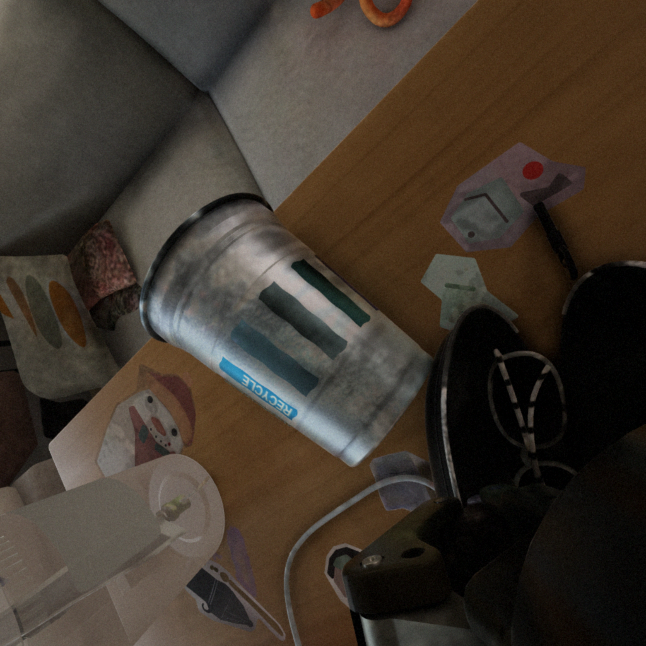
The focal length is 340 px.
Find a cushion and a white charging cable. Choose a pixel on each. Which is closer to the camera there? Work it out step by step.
Cushion: pixel (57, 311), depth ≈ 97.9 cm
White charging cable: pixel (358, 496), depth ≈ 20.8 cm
Depths: 20.8 < 97.9
Closer to the camera: white charging cable
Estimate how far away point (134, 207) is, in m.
1.024
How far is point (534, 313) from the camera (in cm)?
17.0
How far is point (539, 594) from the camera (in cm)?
3.6
